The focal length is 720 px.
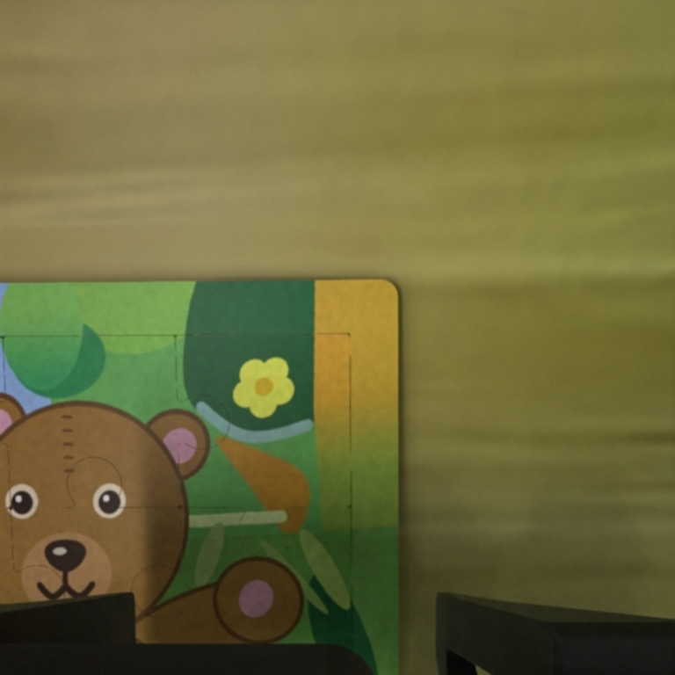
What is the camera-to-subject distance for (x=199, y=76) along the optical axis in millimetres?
171

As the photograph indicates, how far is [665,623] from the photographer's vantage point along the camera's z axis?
0.09 metres

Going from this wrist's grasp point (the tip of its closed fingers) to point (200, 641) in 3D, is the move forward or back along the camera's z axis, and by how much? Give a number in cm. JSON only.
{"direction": "forward", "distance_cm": 1.9}

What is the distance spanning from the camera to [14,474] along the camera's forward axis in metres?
0.17

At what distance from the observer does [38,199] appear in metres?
0.17

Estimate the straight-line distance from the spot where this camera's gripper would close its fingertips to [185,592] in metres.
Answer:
0.03

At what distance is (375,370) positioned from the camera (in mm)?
170

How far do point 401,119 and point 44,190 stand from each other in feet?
0.29

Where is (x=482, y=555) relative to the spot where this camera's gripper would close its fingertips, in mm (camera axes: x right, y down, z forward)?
(47, -8, 22)

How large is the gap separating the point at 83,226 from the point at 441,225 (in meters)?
0.09

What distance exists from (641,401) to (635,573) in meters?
0.04

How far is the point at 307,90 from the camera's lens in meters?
0.17

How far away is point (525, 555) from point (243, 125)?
125 mm

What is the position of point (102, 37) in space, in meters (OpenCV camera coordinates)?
(-0.056, -0.071, 0.171)

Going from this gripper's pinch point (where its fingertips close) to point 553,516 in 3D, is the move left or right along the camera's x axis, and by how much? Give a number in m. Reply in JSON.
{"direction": "right", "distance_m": 0.064}

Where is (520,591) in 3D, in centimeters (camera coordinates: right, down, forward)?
(4.6, 6.3, 18.0)

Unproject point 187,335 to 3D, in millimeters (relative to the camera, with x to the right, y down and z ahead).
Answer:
(-35, -1, 171)

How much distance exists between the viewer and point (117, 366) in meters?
0.17

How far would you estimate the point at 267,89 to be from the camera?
0.562 ft

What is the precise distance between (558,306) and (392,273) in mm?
41

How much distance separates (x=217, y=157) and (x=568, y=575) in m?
0.13

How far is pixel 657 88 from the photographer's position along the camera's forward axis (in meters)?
0.17
